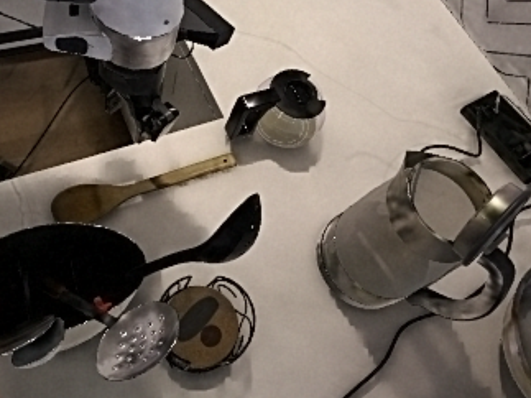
Let's figure out how wide the glass kettle at pixel (401, 240) is. Measure in inches. Return JSON.
Answer: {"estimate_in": 8.6}
Figure out whether the wooden cooking spoon at pixel (92, 201) or the black power strip at pixel (507, 134) is nearer the camera. Return JSON.
Answer: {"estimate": "wooden cooking spoon"}
